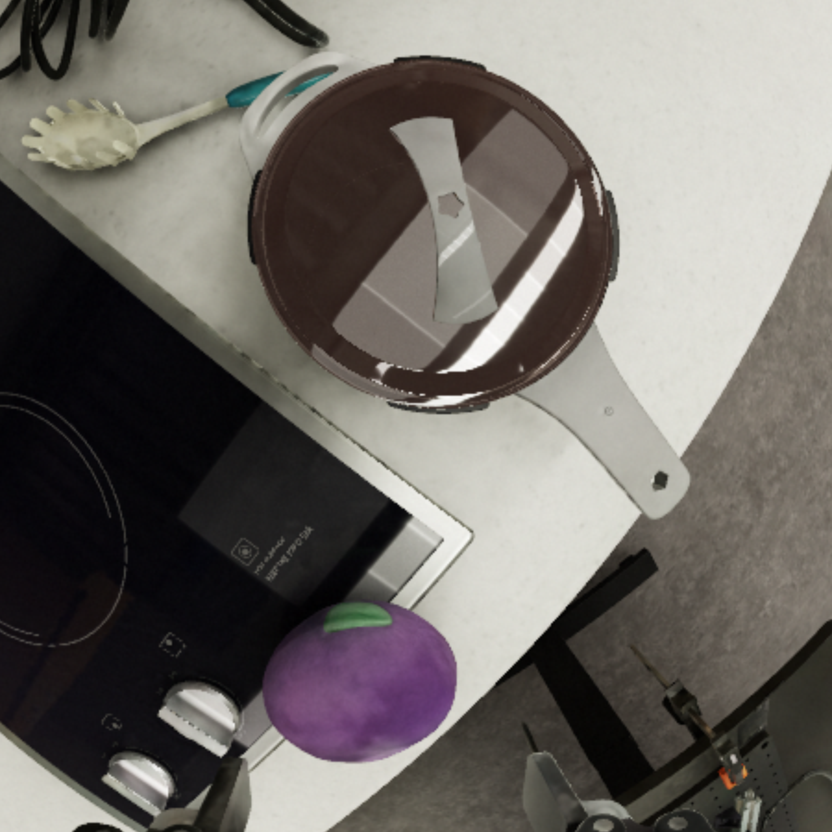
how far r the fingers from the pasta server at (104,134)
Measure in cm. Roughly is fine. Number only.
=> 30
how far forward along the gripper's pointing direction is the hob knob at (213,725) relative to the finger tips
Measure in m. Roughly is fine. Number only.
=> 0.09
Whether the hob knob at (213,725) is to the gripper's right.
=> No
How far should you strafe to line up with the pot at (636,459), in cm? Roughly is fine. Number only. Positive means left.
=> -9
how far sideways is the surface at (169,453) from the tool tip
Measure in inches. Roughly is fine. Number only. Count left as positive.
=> 4
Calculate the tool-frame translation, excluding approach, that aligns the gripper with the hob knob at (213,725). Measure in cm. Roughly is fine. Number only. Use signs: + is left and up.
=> 8, -4
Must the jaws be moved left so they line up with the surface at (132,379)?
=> Yes
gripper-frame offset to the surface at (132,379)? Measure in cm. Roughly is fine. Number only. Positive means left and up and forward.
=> 11, 13, 8
